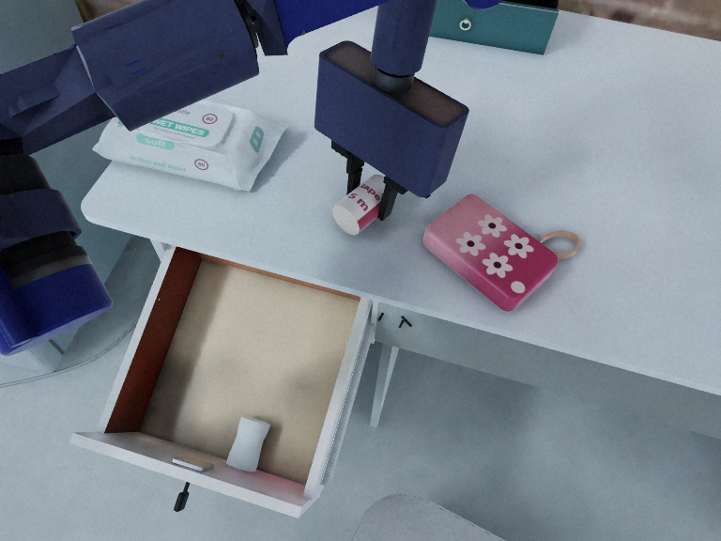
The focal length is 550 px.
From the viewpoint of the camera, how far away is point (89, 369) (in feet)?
4.175

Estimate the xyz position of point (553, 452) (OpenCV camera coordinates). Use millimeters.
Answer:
(423, 399, 1206)

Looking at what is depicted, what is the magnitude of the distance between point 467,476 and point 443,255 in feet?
2.445

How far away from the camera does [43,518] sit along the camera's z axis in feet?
3.606

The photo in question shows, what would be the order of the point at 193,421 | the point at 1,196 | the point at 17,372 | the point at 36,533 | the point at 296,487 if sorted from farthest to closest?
the point at 17,372 → the point at 36,533 → the point at 193,421 → the point at 296,487 → the point at 1,196

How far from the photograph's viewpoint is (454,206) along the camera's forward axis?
0.621 meters

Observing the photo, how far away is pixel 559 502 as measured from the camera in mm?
1149

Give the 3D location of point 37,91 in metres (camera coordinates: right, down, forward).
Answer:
(-0.186, -0.103, 0.315)

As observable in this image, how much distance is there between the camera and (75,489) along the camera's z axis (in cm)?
113.1

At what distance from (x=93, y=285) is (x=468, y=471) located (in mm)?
1029

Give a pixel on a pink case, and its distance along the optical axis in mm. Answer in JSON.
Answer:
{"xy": [513, 260], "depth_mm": 582}

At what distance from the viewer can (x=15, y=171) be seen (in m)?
0.309

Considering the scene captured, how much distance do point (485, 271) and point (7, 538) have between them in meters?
1.099

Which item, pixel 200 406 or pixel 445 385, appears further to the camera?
pixel 445 385

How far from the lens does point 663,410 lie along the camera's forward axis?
74.6 centimetres

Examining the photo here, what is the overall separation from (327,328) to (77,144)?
28.50 inches

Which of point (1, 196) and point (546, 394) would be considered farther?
point (546, 394)

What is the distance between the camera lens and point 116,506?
111.6 centimetres
